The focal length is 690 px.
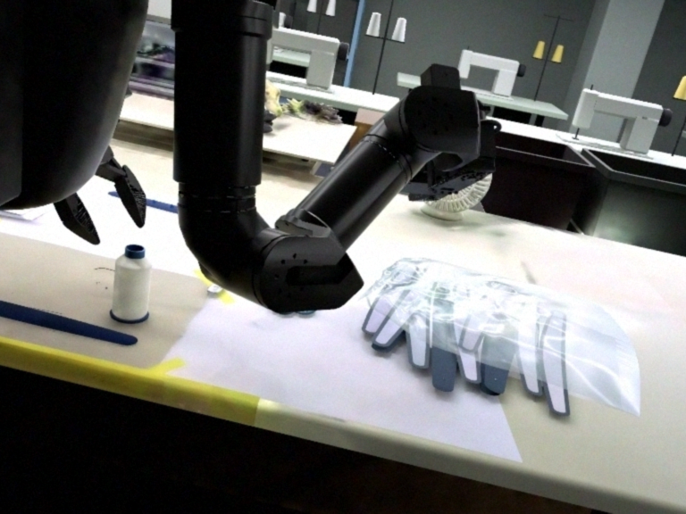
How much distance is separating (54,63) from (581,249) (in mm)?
1539

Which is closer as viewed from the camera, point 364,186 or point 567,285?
point 364,186

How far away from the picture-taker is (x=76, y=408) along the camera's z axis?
1681 millimetres

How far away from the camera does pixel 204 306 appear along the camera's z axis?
1129 mm

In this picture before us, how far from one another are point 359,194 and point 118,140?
1.399 metres

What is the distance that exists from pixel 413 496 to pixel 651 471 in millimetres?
777

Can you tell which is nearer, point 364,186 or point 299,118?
point 364,186

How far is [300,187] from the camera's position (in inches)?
73.84

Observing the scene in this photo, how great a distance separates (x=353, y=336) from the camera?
1132 mm

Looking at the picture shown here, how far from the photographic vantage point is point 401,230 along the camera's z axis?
1.699m

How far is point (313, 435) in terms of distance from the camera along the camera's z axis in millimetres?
904

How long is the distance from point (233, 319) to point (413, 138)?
489 mm

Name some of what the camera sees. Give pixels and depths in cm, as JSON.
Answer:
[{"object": "clear plastic bag", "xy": [583, 347], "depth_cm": 119.1}, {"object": "white thread spool", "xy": [136, 307], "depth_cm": 102.4}, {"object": "blue strap", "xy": [55, 323], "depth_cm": 98.6}]

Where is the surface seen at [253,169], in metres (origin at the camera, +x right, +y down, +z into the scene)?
(-0.084, -0.082, 0.649)

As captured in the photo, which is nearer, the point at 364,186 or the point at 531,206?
the point at 364,186

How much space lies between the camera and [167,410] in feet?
5.722

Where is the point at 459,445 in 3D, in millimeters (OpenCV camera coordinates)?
(153, 247, 906)

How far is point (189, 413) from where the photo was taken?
174.8 centimetres
